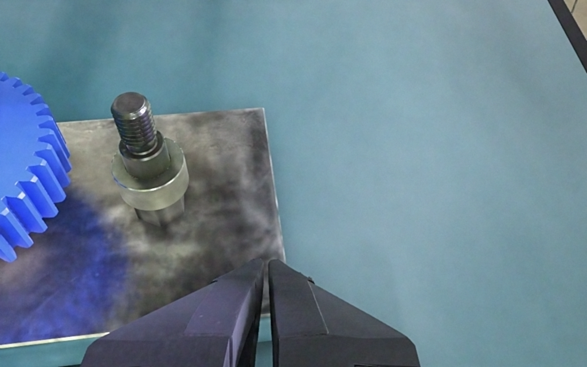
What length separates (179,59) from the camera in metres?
0.287

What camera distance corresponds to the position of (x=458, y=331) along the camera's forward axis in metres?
0.196

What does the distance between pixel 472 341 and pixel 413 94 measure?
0.137 m

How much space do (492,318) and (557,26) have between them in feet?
0.696

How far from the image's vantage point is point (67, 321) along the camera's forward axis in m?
0.167

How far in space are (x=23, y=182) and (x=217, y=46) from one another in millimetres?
168

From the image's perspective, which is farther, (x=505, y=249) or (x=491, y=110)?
(x=491, y=110)

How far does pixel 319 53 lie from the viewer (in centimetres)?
29.4

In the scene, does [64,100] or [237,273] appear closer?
[237,273]

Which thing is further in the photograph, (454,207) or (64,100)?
(64,100)

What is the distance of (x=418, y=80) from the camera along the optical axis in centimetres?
28.3

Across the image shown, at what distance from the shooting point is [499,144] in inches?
10.05

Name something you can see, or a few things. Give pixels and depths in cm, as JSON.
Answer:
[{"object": "spacer collar", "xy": [139, 188], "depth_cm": 16.8}]

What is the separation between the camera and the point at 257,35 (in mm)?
303

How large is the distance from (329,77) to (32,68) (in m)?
0.165

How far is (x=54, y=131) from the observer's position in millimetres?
171

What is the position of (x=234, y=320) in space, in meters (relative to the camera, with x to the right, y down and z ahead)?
(-0.012, 0.027, 0.099)

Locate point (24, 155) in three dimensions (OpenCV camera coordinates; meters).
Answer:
(-0.084, -0.009, 0.157)
